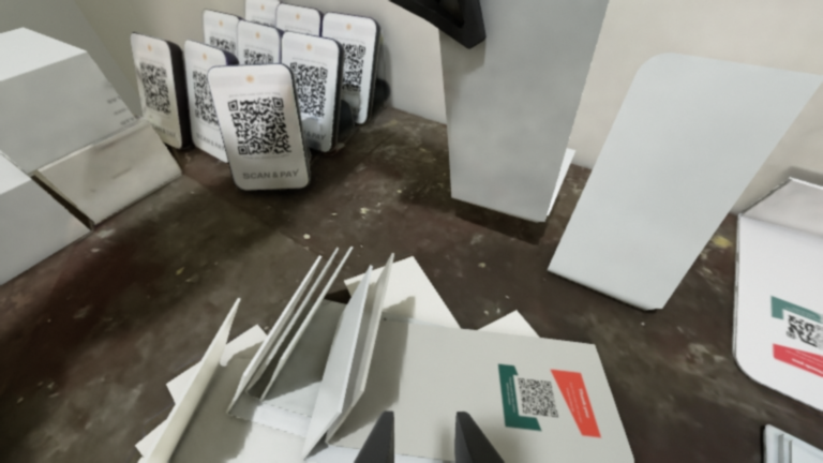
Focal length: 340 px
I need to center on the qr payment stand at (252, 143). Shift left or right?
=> left
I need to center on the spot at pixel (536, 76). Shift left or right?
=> right
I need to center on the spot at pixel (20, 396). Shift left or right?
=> left
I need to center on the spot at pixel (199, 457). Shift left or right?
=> left
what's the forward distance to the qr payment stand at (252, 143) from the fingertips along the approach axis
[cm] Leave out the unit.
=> 36.5
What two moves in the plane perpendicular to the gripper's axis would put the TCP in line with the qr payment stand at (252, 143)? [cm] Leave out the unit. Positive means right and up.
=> -20.5, 6.6
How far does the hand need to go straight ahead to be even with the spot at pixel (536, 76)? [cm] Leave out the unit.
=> 16.6
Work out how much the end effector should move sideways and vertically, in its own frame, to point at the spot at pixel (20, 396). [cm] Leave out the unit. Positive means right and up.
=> -34.3, -14.1
